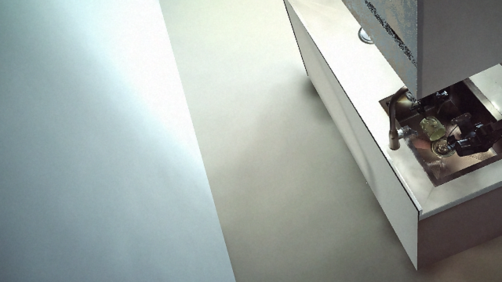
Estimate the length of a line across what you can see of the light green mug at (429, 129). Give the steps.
True span ~ 8.5 cm
Edge pixels: (425, 133), (439, 122)
Span in pixels = sqrt((439 - 425)**2 + (133 - 122)**2) = 18 px
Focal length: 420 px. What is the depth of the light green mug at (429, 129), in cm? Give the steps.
Distance from the camera = focal length * true span / span in pixels = 420 * 8.5 / 18 = 198.3 cm
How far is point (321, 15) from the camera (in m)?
2.40
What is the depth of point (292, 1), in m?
2.47
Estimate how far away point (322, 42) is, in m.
2.28
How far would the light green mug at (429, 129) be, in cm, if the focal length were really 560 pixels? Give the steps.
Distance from the camera = focal length * true span / span in pixels = 560 * 8.5 / 18 = 264.4 cm
